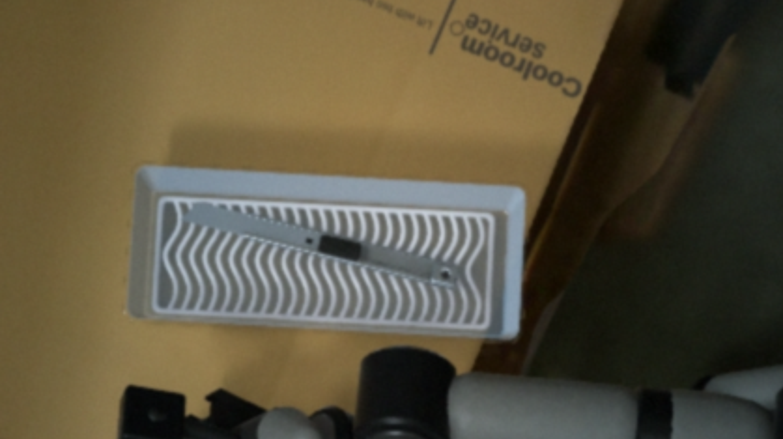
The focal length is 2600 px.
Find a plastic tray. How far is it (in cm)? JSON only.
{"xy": [460, 195], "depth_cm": 188.4}
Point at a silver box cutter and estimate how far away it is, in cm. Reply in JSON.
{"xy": [428, 271], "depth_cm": 190.2}
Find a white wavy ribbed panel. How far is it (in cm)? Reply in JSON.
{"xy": [490, 253], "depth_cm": 190.5}
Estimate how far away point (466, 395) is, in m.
1.680
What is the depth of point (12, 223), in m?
1.910
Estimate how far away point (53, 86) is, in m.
1.921
